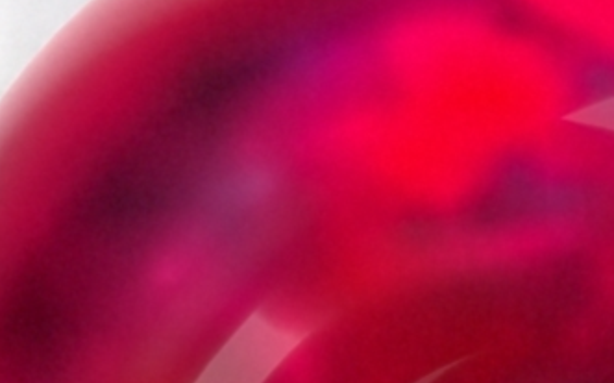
### i need the depth for the spot at pixel <76, 276>
7.1 cm

### Camera-to-spot at pixel <516, 376> range?
6.9 cm

### Can you see whether the spot at pixel <0, 43> or the spot at pixel <209, 147> is farther from the camera?
The spot at pixel <0, 43>

### How far does the camera sit from the spot at pixel <272, 321>?
6.8 cm

### What's the z-distance of the spot at pixel <526, 287> from the camera?
6.7 cm

